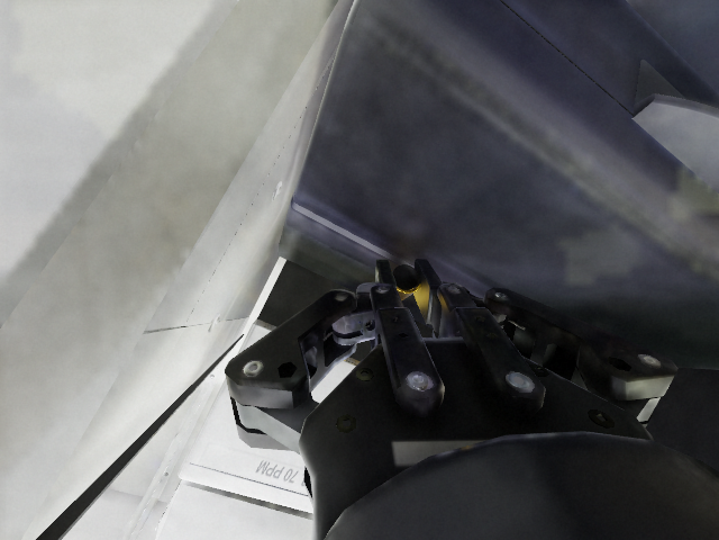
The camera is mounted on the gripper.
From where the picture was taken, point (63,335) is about 3.7 cm away.
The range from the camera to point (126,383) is 7.1 cm.
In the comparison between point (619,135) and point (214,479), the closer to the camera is point (619,135).
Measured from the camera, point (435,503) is 3.4 cm away.
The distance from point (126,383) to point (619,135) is 17.6 cm.
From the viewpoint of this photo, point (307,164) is 14.5 cm away.
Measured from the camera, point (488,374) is 7.5 cm away.
